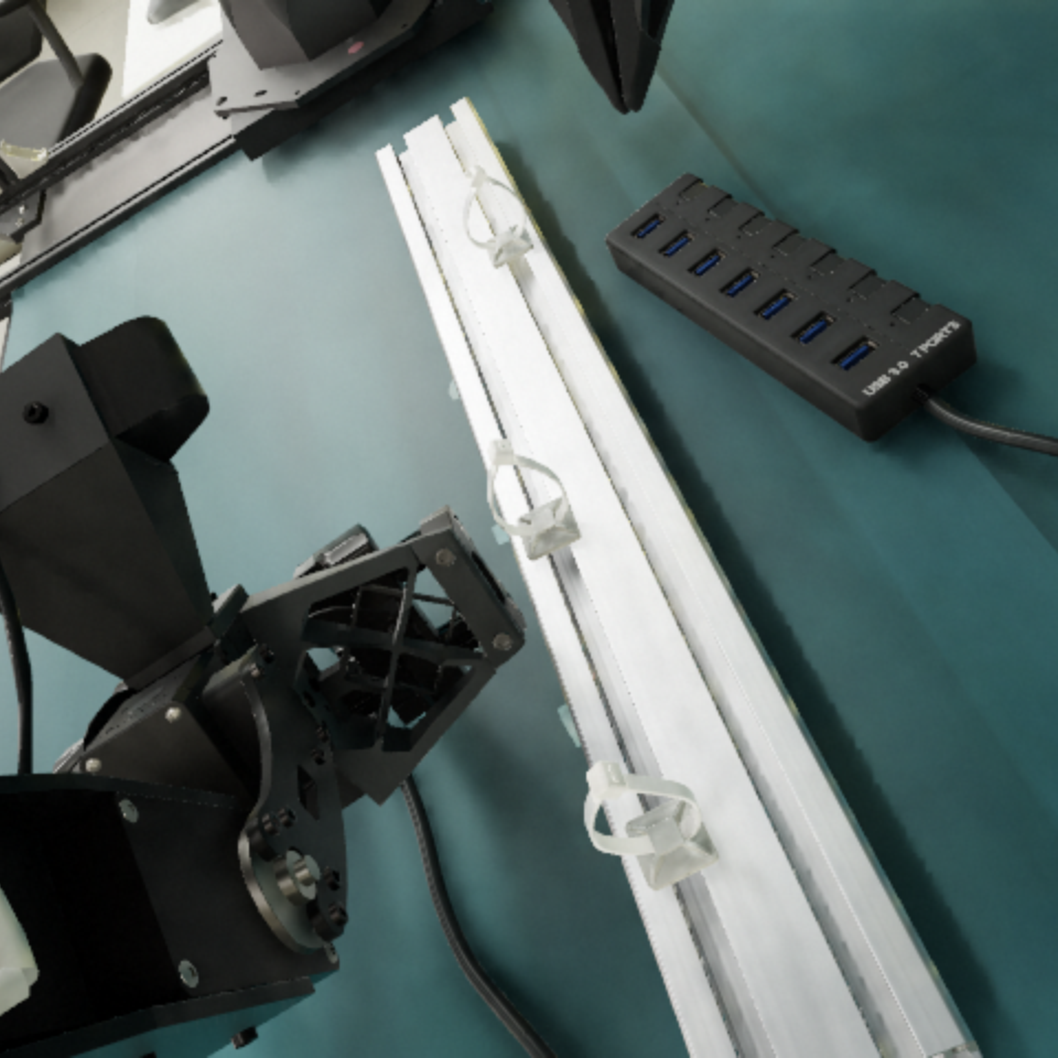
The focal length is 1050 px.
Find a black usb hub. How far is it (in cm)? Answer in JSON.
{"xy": [785, 311], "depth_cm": 38.4}
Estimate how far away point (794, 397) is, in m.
0.39
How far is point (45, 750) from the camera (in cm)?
46.9
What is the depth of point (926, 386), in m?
0.35
